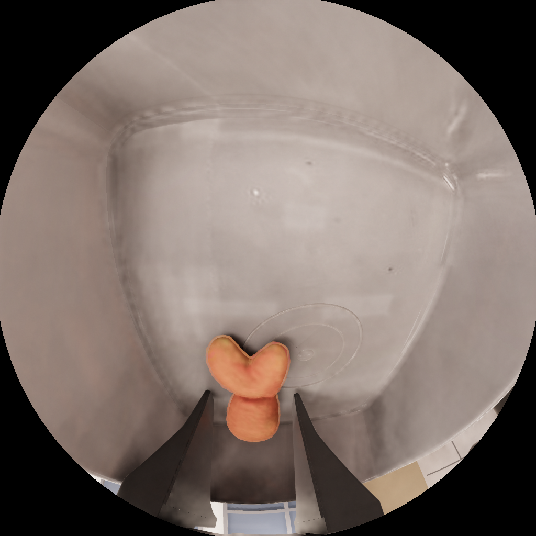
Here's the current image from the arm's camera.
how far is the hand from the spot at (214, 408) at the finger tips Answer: 0.034 meters
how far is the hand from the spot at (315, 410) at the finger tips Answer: 0.057 meters
